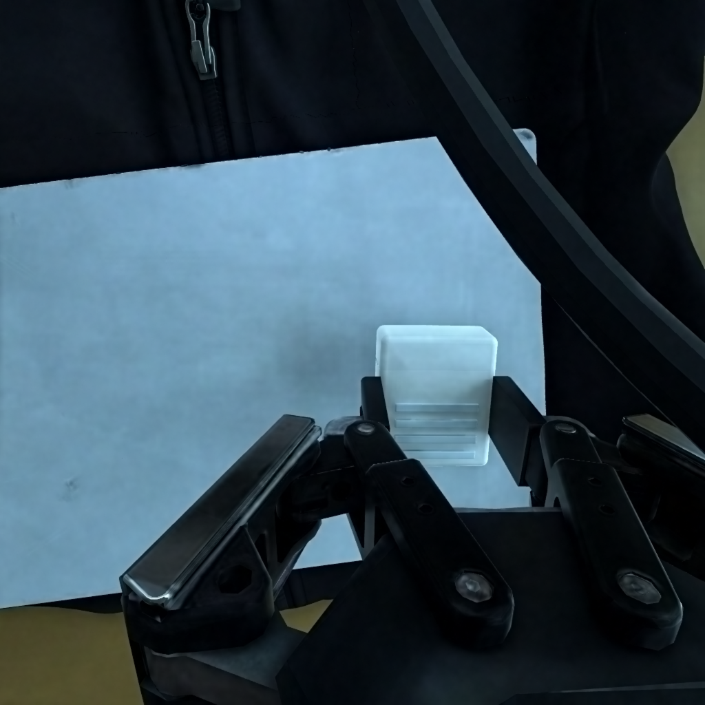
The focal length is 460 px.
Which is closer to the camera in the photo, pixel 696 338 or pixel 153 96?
pixel 696 338

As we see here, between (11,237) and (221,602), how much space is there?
7.81 inches

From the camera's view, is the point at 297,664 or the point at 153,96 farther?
the point at 153,96

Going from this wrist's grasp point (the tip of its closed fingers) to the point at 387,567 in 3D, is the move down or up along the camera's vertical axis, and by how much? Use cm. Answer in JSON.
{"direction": "down", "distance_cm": 2.2}

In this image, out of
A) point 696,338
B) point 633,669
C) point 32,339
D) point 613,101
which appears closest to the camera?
point 696,338

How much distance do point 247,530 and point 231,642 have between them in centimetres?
2.0

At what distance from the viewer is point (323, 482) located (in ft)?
0.389

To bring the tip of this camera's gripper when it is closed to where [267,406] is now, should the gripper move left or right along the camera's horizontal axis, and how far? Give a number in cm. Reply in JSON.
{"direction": "left", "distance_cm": 7.0}

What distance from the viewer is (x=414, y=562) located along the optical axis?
0.077 m

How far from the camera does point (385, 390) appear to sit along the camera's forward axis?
0.540 feet

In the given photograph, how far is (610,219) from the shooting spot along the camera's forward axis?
0.200 metres

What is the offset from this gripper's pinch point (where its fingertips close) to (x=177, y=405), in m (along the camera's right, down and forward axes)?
(-0.112, 0.008, 0.046)

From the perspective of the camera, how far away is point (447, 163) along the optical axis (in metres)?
0.200

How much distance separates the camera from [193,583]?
76mm

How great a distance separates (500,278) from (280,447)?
0.479ft

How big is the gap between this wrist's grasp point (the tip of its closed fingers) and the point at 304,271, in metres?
0.082

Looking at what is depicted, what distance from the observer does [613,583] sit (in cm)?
7.1

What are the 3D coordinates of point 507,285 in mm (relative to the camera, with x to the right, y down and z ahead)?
(71, -31, 214)

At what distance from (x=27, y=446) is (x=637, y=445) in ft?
0.815

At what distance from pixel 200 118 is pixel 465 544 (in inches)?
7.80

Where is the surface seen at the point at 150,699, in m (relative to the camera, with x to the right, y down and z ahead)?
(-0.034, 0.059, 0.079)

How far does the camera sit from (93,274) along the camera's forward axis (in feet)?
0.668

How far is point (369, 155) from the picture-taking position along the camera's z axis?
198 mm

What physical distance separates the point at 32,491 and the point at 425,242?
8.72 inches

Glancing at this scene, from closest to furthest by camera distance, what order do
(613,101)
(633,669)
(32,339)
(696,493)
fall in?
(633,669), (696,493), (613,101), (32,339)

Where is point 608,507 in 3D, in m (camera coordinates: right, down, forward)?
(0.049, 0.029, 0.088)
